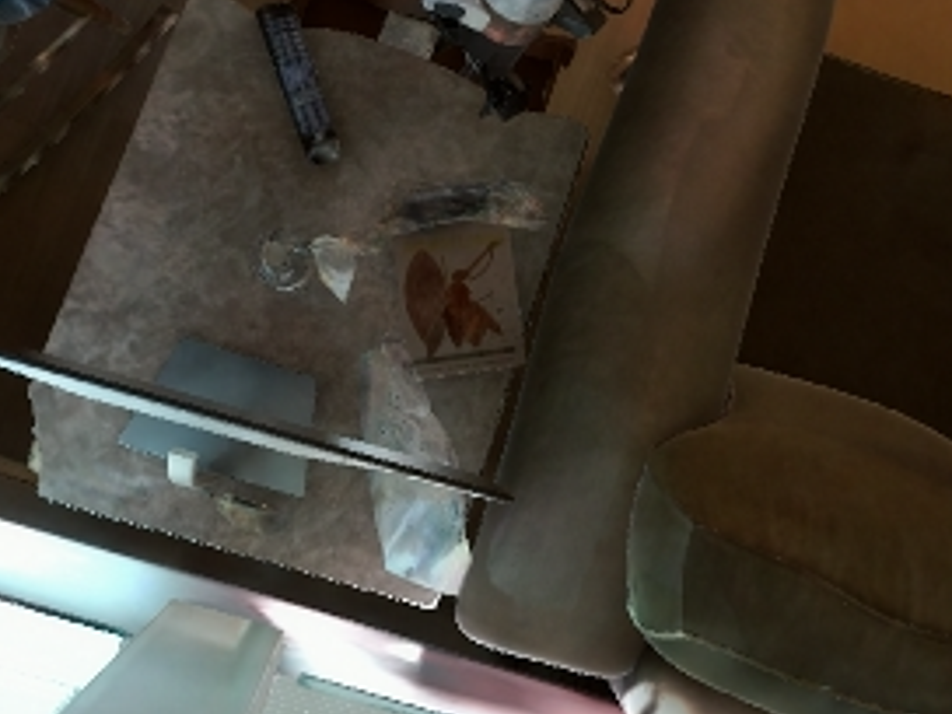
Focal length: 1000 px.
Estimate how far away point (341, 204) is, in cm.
128.5
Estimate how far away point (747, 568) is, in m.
0.987
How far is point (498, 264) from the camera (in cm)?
130.0
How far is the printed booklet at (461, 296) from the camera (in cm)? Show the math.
Actual size: about 15.2 cm
Endpoints: (399, 305), (517, 290)
Size in the image = sqrt((517 - 399)^2 + (305 - 290)^2) = 119 px
Distance = focal length * actual size / size in the image = 1000 * 15.2 / 119 = 127.7 cm
